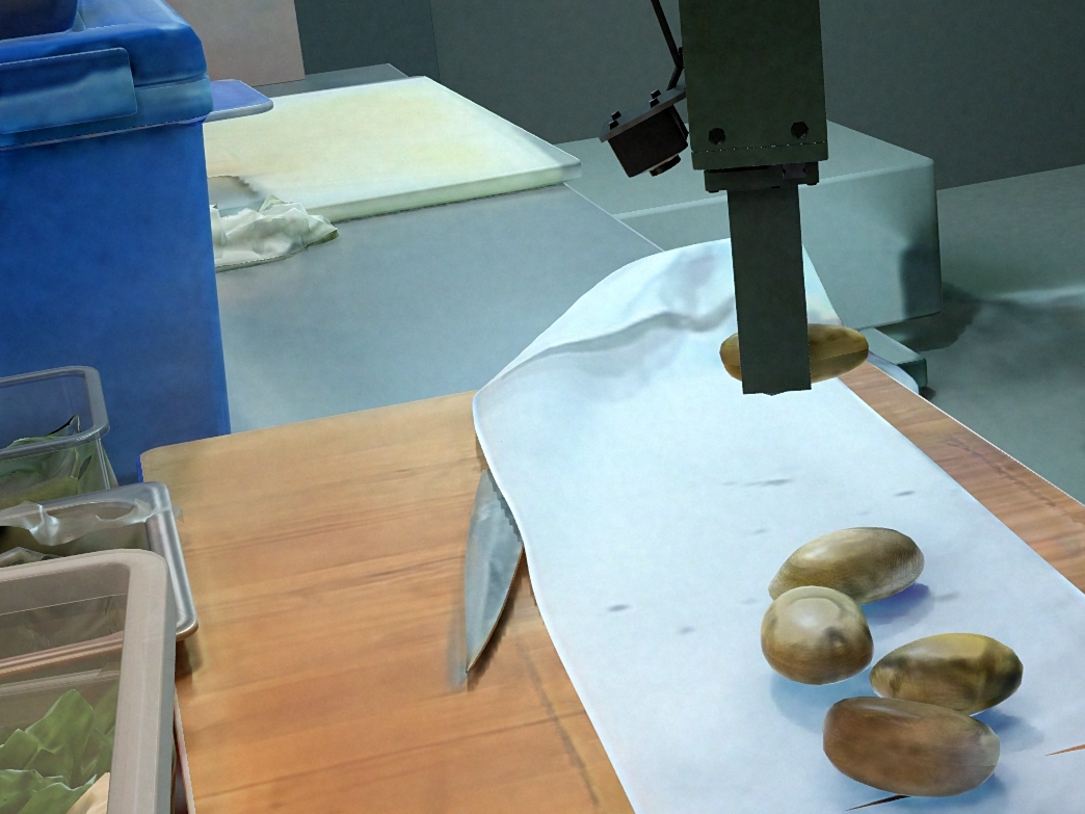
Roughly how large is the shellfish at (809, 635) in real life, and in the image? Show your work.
Physical size ≈ 4.0 cm
Edge pixels: (759, 635), (871, 635)
Size in the image = 871 − 759 = 112 px
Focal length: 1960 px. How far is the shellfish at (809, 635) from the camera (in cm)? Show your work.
Distance from the camera = focal length × physical size ÷ size in the image = 1960 × 4.0 ÷ 112 = 70.0 cm
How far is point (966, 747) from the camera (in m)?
0.600
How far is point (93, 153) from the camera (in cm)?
101.6
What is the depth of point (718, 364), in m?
1.056
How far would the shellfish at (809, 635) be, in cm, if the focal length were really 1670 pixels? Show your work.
Distance from the camera = focal length × physical size ÷ size in the image = 1670 × 4.0 ÷ 112 = 59.6 cm
